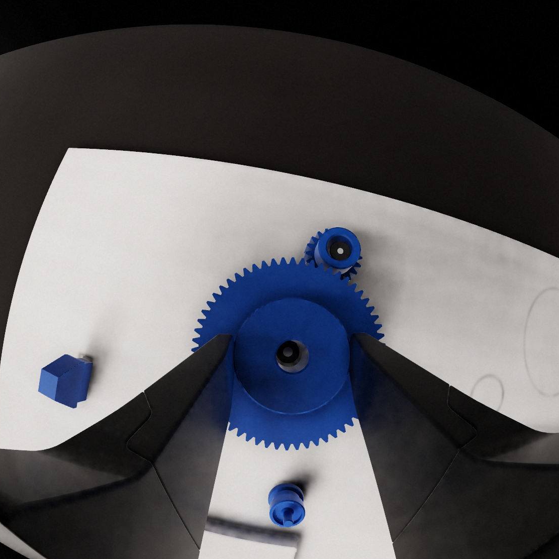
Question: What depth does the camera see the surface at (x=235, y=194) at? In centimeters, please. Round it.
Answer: The camera is 13 cm from the surface at (x=235, y=194).

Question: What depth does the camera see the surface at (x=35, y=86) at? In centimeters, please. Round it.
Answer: The camera is 16 cm from the surface at (x=35, y=86).

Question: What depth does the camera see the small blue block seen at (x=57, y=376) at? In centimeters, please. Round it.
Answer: The camera is 9 cm from the small blue block seen at (x=57, y=376).

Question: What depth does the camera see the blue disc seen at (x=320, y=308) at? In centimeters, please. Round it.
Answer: The camera is 9 cm from the blue disc seen at (x=320, y=308).

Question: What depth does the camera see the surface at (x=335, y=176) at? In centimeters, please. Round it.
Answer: The camera is 14 cm from the surface at (x=335, y=176).

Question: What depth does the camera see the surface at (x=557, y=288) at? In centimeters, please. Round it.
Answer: The camera is 13 cm from the surface at (x=557, y=288).

